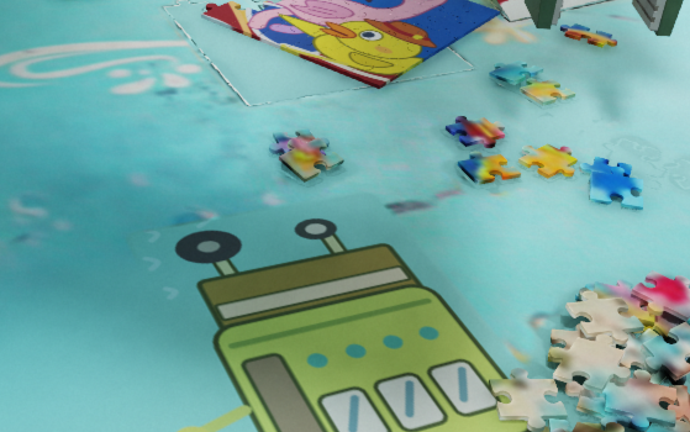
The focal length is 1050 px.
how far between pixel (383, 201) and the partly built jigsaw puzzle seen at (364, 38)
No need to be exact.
around 5 in
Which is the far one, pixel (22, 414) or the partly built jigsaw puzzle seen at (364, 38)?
the partly built jigsaw puzzle seen at (364, 38)
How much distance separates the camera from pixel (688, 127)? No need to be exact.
around 16 in
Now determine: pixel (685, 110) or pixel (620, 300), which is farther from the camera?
pixel (685, 110)
